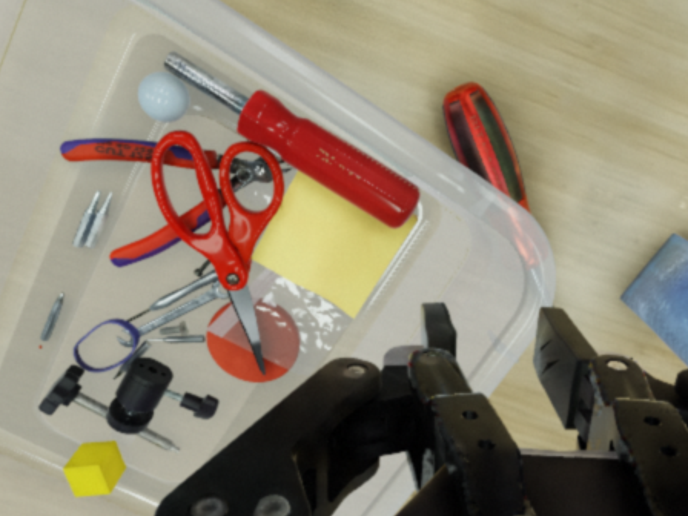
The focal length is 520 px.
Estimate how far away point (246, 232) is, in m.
0.313
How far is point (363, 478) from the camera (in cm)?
12.2
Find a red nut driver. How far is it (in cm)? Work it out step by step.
Position in the image: (277, 135)
Edge pixels: (165, 58), (412, 212)
Span in the image = sqrt((412 - 165)**2 + (212 - 58)**2) = 291 px
Real span ~ 15.7 cm
Distance = focal length * real span / span in the image = 520 * 15.7 / 291 = 28.1 cm
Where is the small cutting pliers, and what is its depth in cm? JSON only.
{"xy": [114, 152], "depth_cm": 30.3}
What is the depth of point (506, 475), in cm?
8.3
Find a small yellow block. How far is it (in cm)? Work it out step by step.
Position in the image: (86, 467)
Edge pixels: (92, 442), (96, 494)
Span in the image = sqrt((96 - 92)**2 + (494 - 442)**2) = 52 px
Real span ~ 3.8 cm
Distance = focal length * real span / span in the image = 520 * 3.8 / 52 = 38.0 cm
